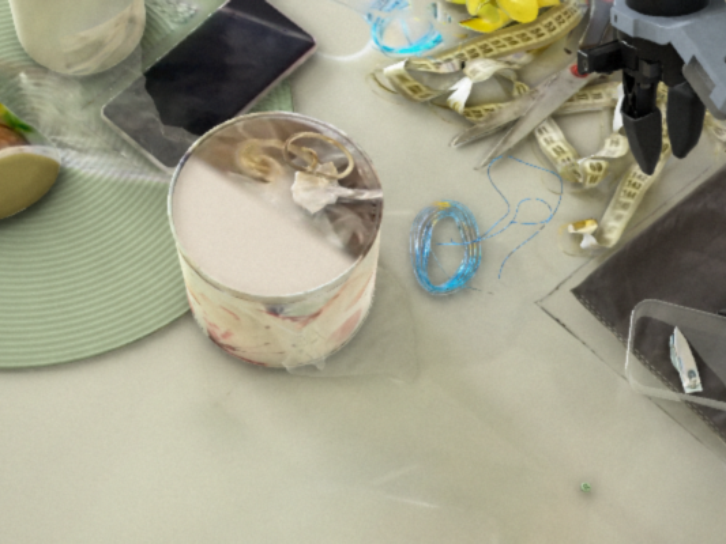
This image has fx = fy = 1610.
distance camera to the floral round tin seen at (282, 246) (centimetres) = 99.2
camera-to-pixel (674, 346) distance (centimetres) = 106.6
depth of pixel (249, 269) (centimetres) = 98.4
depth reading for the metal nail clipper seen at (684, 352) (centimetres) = 106.5
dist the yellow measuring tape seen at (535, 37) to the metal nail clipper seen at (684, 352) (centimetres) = 26.5
